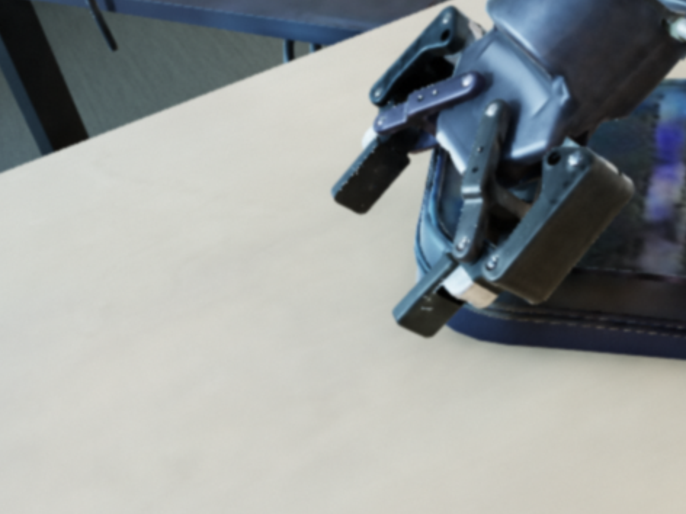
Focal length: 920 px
The depth at the spot at pixel (355, 249) is 47.8 centimeters.
The spot at pixel (497, 458) is at a depth of 37.2 centimeters.
From the camera, the spot at pixel (313, 23) is more distant than the spot at pixel (224, 455) by 28.8 centimeters.
The distance from the camera to the spot at pixel (404, 68) is 44.1 centimeters.
The distance from the camera to the spot at pixel (525, 96) is 37.3 centimeters.
The spot at pixel (266, 433) has a depth from the camera of 39.8 centimeters.
